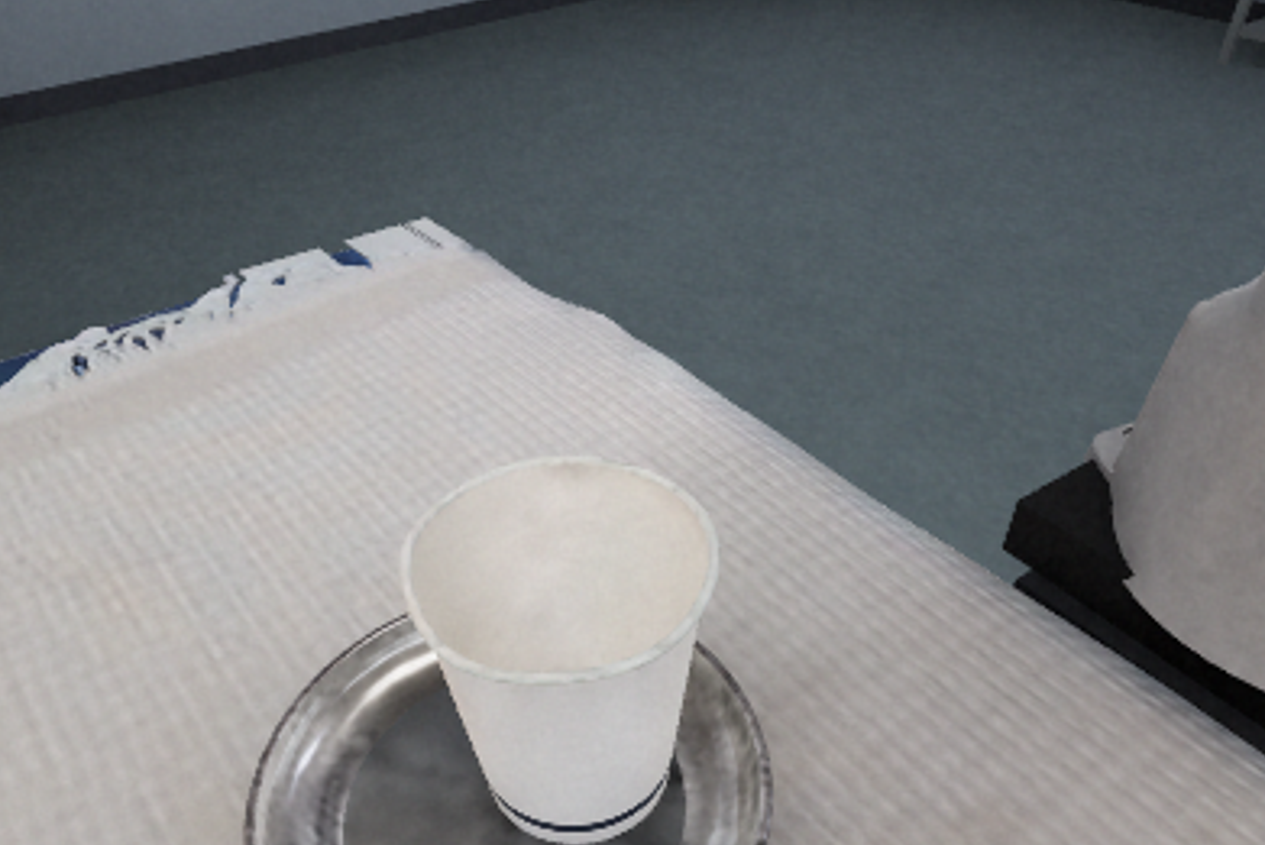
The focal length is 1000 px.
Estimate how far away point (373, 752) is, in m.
0.294
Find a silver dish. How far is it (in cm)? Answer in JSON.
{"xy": [386, 762], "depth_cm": 29.1}
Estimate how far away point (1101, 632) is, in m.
0.376
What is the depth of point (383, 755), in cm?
29.3
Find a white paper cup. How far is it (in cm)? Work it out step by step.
Location: (525, 590)
Edge pixels: (510, 463), (663, 786)
Apparent size = sqrt((663 - 510)**2 + (786 - 463)**2) = 357 px
Physical size ~ 9.4 cm
Depth = focal length * physical size / apparent size = 1000 * 9.4 / 357 = 26.3 cm
